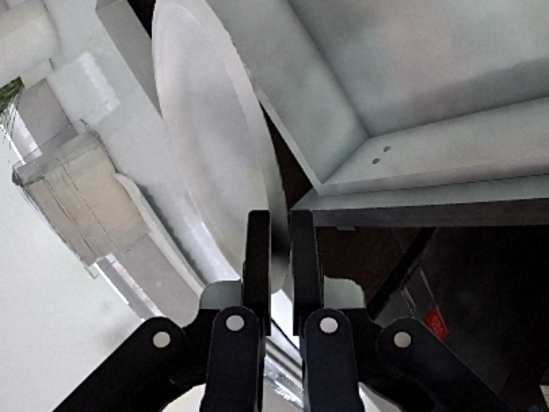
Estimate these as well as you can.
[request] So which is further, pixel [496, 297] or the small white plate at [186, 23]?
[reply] pixel [496, 297]
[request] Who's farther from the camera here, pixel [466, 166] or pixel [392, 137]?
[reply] pixel [392, 137]
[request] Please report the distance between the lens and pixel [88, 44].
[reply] 36.2 cm
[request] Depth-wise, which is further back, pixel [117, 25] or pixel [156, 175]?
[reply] pixel [156, 175]
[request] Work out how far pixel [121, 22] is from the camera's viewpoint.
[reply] 31.2 cm
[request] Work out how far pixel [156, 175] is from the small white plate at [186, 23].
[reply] 35.2 cm
